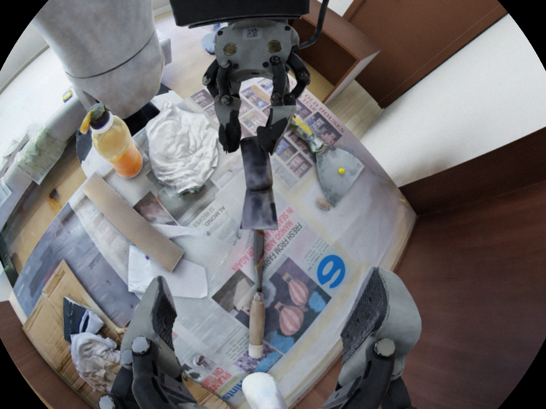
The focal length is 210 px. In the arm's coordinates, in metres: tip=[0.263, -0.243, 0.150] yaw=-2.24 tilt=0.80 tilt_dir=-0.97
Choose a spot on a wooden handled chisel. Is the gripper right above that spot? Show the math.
Wooden handled chisel: at (259, 318)
Where the gripper would land: (228, 258)
Error right in the picture ≈ 0.048 m
Error up in the picture ≈ -0.099 m
Picture right, in the arm's axes = (cos(yaw), sin(yaw)) = (cos(-2.24), sin(-2.24)) = (-0.620, -0.784)
Picture up, in the arm's axes = (-sin(yaw), cos(yaw)) = (0.784, -0.620)
Move = error right * picture right + error up * picture up = 0.048 * (-0.620, -0.784) + (-0.099) * (0.784, -0.620) = (-0.107, 0.024) m
New position = tip + move = (0.263, -0.243) + (-0.107, 0.024) = (0.156, -0.219) m
Distance to move = sqrt((-0.107)^2 + 0.024^2) = 0.110 m
Lined up (within 0.02 m)? 0.110 >= 0.02, so no
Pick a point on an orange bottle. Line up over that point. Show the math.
Orange bottle: at (116, 140)
Where the gripper would land: (228, 258)
Error right in the picture ≈ -0.171 m
Error up in the picture ≈ 0.143 m
Picture right, in the arm's axes = (cos(yaw), sin(yaw)) = (cos(-2.24), sin(-2.24)) = (-0.620, -0.784)
Picture up, in the arm's axes = (-sin(yaw), cos(yaw)) = (0.784, -0.620)
Move = error right * picture right + error up * picture up = -0.171 * (-0.620, -0.784) + 0.143 * (0.784, -0.620) = (0.218, 0.045) m
New position = tip + move = (0.263, -0.243) + (0.218, 0.045) = (0.481, -0.198) m
Distance to move = sqrt(0.218^2 + 0.045^2) = 0.223 m
Lined up before the move (within 0.02 m)? 0.223 >= 0.02, so no
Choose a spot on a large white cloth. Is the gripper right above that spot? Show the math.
Large white cloth: at (184, 165)
Where the gripper would land: (228, 258)
Error right in the picture ≈ -0.084 m
Error up in the picture ≈ 0.150 m
Picture right, in the arm's axes = (cos(yaw), sin(yaw)) = (cos(-2.24), sin(-2.24)) = (-0.620, -0.784)
Picture up, in the arm's axes = (-sin(yaw), cos(yaw)) = (0.784, -0.620)
Move = error right * picture right + error up * picture up = -0.084 * (-0.620, -0.784) + 0.150 * (0.784, -0.620) = (0.170, -0.027) m
New position = tip + move = (0.263, -0.243) + (0.170, -0.027) = (0.433, -0.270) m
Distance to move = sqrt(0.170^2 + (-0.027)^2) = 0.172 m
Lined up (within 0.02 m)? 0.172 >= 0.02, so no
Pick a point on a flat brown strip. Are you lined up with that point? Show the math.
Flat brown strip: at (160, 252)
Where the gripper would land: (228, 258)
Error right in the picture ≈ -0.115 m
Error up in the picture ≈ 0.005 m
Picture right, in the arm's axes = (cos(yaw), sin(yaw)) = (cos(-2.24), sin(-2.24)) = (-0.620, -0.784)
Picture up, in the arm's axes = (-sin(yaw), cos(yaw)) = (0.784, -0.620)
Move = error right * picture right + error up * picture up = -0.115 * (-0.620, -0.784) + 0.005 * (0.784, -0.620) = (0.075, 0.087) m
New position = tip + move = (0.263, -0.243) + (0.075, 0.087) = (0.338, -0.156) m
Distance to move = sqrt(0.075^2 + 0.087^2) = 0.115 m
Lined up (within 0.02 m)? 0.115 >= 0.02, so no
